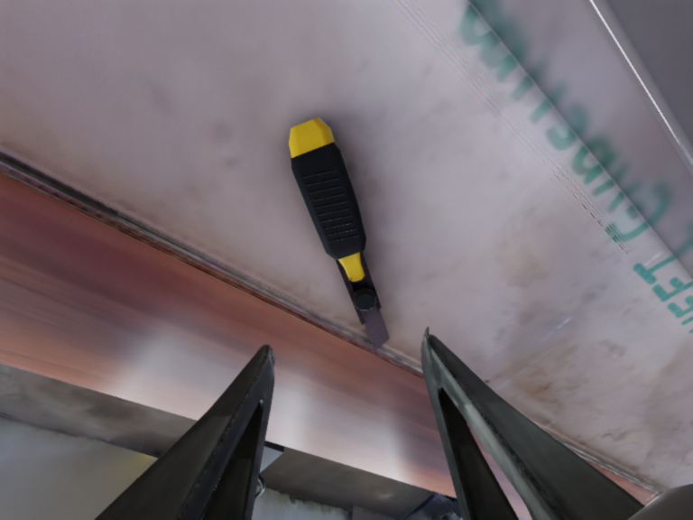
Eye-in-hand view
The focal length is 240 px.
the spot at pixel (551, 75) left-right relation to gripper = right
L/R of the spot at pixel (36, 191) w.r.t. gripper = left
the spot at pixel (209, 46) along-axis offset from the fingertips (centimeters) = 11
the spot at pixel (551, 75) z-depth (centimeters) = 14
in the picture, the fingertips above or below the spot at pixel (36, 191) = below
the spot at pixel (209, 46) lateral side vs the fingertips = left
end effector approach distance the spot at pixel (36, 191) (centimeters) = 9
